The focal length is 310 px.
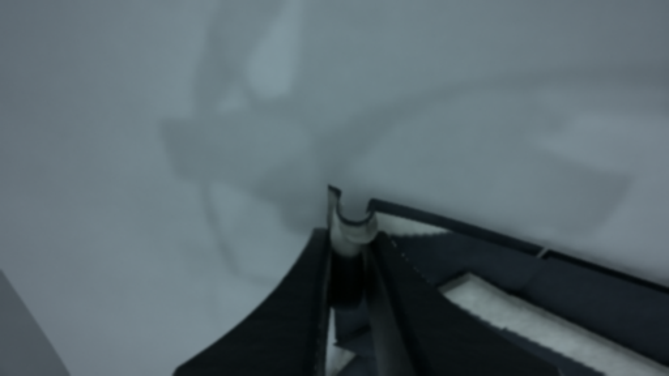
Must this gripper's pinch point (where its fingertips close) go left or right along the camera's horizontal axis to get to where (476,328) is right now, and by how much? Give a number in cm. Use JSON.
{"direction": "right", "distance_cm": 2.2}

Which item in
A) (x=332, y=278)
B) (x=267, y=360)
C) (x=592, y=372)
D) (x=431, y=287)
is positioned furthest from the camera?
(x=592, y=372)

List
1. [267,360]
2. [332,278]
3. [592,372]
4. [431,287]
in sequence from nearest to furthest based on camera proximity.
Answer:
[267,360] < [431,287] < [332,278] < [592,372]

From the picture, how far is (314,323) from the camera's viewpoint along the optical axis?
2.41 inches

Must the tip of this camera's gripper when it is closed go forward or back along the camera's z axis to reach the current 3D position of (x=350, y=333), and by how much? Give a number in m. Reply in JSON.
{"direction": "forward", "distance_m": 0.032}

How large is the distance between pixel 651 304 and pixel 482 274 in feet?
0.175

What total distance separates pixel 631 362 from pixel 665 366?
1.5cm

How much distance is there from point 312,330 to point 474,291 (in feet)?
0.242

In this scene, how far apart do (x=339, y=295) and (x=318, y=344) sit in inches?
1.75

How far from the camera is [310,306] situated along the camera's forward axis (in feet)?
0.221

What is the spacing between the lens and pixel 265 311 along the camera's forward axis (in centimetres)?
6.5

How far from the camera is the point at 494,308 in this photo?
0.112 metres

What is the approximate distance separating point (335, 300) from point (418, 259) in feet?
0.110

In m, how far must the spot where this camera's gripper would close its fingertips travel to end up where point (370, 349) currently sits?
0.060

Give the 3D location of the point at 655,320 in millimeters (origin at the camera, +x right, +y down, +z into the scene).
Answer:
(109, 45, 106)

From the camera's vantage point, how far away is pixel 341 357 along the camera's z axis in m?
0.172

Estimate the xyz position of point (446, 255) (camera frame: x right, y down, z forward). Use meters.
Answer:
(0.039, 0.023, 0.108)

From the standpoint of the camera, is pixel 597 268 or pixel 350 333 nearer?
pixel 597 268

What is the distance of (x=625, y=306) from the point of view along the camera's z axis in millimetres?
105

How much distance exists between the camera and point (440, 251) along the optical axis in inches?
4.22

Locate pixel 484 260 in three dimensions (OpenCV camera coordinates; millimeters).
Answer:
(51, 25, 106)

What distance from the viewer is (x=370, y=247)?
0.097 metres

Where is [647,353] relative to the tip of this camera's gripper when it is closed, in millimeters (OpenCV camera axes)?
(111, 37, 0)

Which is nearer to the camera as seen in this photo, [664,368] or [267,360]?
[267,360]

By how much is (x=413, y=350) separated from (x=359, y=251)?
0.156ft

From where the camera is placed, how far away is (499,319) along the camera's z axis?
0.114 m
